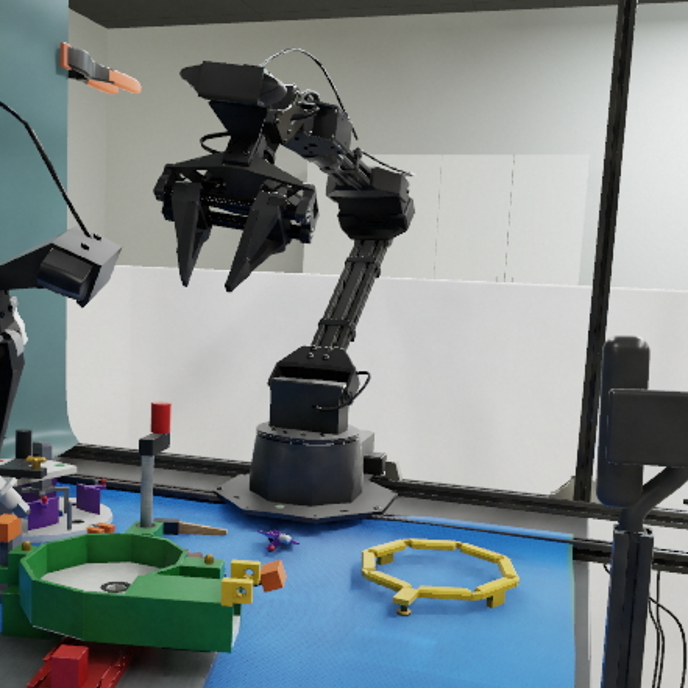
What's the front-to-back distance from the slide near x=81, y=674 to point x=60, y=17, relative to the camera in centimetres? Answer: 66.1 centimeters
Which of these two is further from the camera: point x=353, y=184, the ring near x=500, y=587? Answer: point x=353, y=184
Hey, which is nearer the camera, point x=674, y=517 or point x=236, y=217? Answer: point x=236, y=217
Is point x=13, y=610 nearer than 100 centimeters to the camera or not? Answer: yes
Tell me how far into the scene point x=461, y=506 sits, measured from the camera. (in centimetres) Answer: 110.5 centimeters
